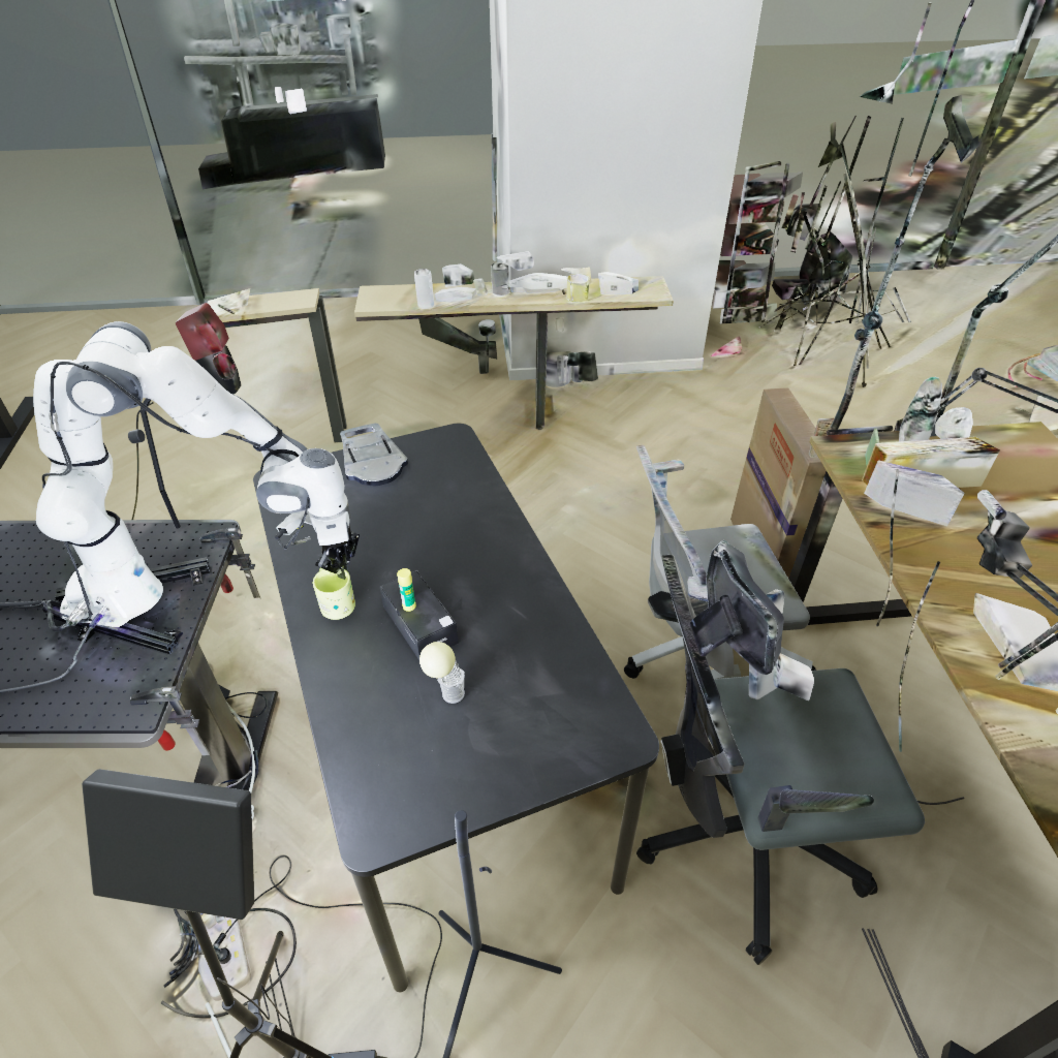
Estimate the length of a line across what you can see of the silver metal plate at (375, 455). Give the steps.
True size: about 16.9 cm
Edge pixels: (344, 460), (399, 449)
Size in the image = sqrt((399 - 344)^2 + (460 - 449)^2) = 56 px
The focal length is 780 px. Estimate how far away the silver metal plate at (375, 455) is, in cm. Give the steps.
Depth = focal length * true size / size in the image = 780 * 16.9 / 56 = 235.4 cm
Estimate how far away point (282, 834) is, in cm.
226.1
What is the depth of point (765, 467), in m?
2.832
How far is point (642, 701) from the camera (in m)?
2.592
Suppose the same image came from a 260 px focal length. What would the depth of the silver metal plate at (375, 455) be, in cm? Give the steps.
Depth = focal length * true size / size in the image = 260 * 16.9 / 56 = 78.5 cm
